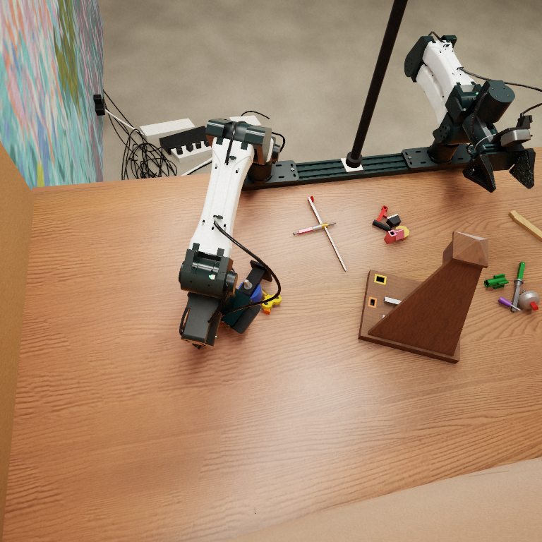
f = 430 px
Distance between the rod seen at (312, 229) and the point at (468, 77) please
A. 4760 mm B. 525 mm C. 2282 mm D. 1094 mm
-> B.
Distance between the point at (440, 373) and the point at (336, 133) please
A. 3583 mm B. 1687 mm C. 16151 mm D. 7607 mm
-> B.
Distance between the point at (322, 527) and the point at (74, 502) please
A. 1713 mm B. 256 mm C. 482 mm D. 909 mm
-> C.
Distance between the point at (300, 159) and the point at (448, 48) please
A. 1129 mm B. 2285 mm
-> A.
